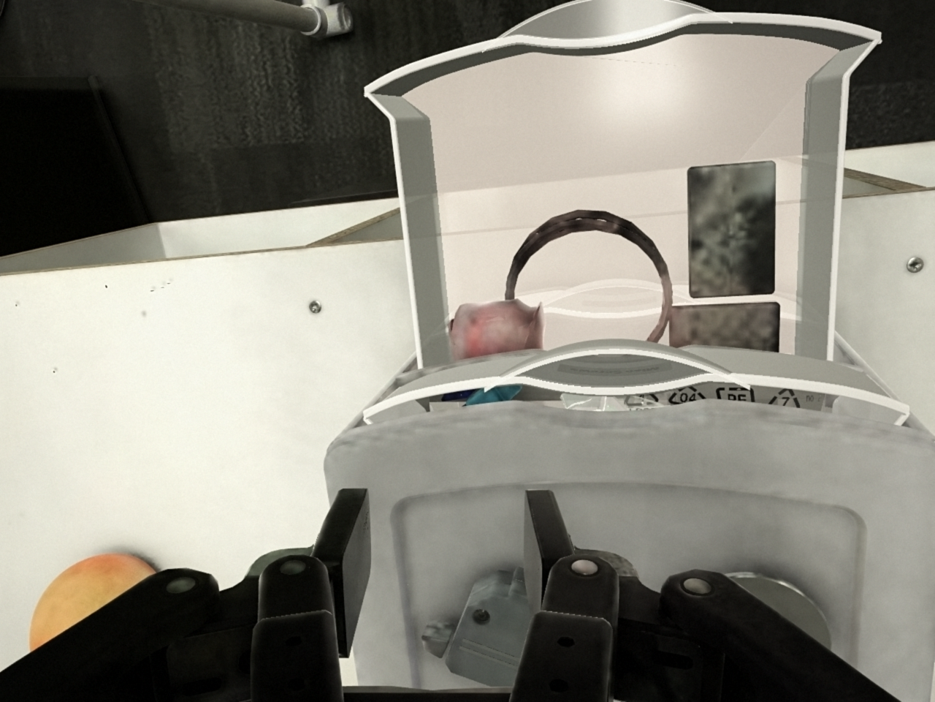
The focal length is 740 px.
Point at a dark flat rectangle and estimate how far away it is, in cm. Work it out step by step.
Pixel: (722, 213)
Endpoints: (731, 163), (733, 296)
Apparent span = √((733 - 731)² + (296 - 163)²) = 133 px
Real span ≈ 5.2 cm
Depth = focal length × real span / apparent span = 740 × 5.2 / 133 = 28.9 cm
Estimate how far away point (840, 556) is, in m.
0.211
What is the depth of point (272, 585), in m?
0.127
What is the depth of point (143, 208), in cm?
128.0
